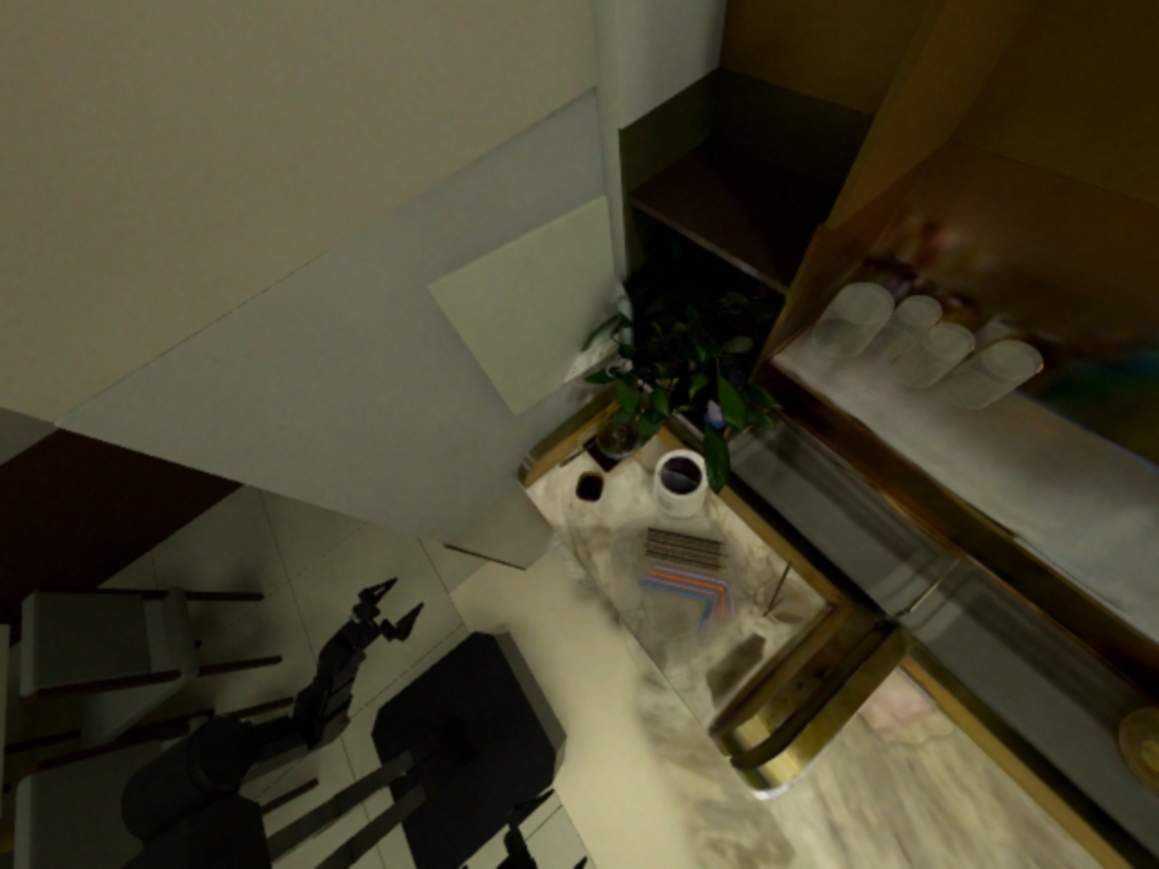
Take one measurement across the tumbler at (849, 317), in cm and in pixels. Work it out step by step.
True span: about 7.5 cm
Edges: (829, 302), (874, 336)
Apparent span = sqrt((874 - 829)^2 + (336 - 302)^2) = 56 px
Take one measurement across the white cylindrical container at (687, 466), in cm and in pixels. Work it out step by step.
True span: about 18.8 cm
Edges: (680, 448), (680, 517)
Apparent span = 517 - 448 = 69 px
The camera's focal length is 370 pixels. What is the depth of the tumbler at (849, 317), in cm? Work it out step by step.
Depth = focal length * true span / apparent span = 370 * 7.5 / 56 = 49.6 cm
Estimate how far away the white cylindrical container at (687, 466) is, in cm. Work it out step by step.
Depth = focal length * true span / apparent span = 370 * 18.8 / 69 = 100.8 cm
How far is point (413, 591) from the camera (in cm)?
194.7
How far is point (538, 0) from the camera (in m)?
0.391
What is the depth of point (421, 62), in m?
0.367
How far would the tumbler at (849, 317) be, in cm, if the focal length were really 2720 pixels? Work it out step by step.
Depth = focal length * true span / apparent span = 2720 * 7.5 / 56 = 364.3 cm
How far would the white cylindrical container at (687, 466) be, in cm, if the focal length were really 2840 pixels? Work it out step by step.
Depth = focal length * true span / apparent span = 2840 * 18.8 / 69 = 773.8 cm
